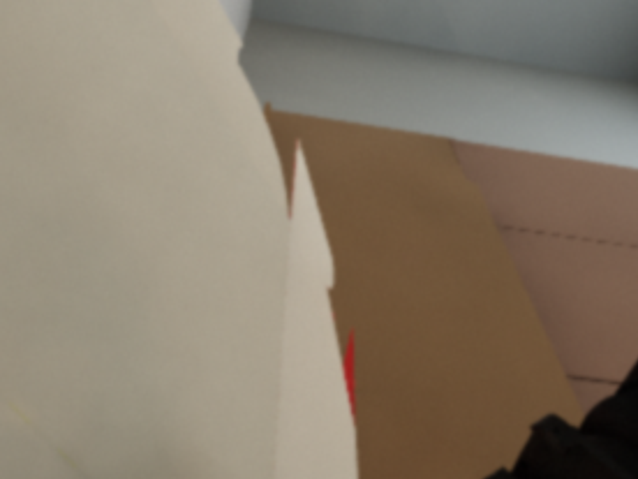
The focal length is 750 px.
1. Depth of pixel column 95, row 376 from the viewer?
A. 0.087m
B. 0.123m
A.
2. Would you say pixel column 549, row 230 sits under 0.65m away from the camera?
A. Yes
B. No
B.
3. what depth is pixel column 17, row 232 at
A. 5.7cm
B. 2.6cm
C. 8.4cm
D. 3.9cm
C.
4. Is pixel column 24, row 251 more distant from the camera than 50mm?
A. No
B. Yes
B.
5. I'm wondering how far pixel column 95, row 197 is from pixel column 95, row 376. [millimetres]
27mm.
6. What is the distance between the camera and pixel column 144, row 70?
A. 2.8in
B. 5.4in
B.
